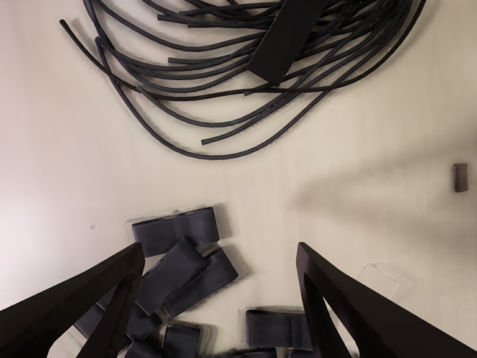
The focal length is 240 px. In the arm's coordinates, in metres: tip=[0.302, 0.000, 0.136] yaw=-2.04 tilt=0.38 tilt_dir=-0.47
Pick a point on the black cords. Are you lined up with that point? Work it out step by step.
Black cords: at (363, 76)
Spot straight below the gripper: (225, 226)
Error right in the image ≈ 0.092 m
Error up in the image ≈ 0.103 m
Image right, in the arm's axes = (cos(yaw), sin(yaw)) = (cos(-2.04), sin(-2.04)) = (-0.452, -0.892)
Image up, in the arm's axes = (-sin(yaw), cos(yaw)) = (0.892, -0.452)
Move = error right × image right + error up × image up = 0.092 × (-0.452, -0.892) + 0.103 × (0.892, -0.452) = (0.050, -0.129) m
Target = tip + move = (0.302, 0.000) + (0.050, -0.129) = (0.352, -0.129) m
Length of the move = √(0.050² + (-0.129)²) = 0.138 m
Lined up (within 0.02 m)? 0.138 ≥ 0.02, so no
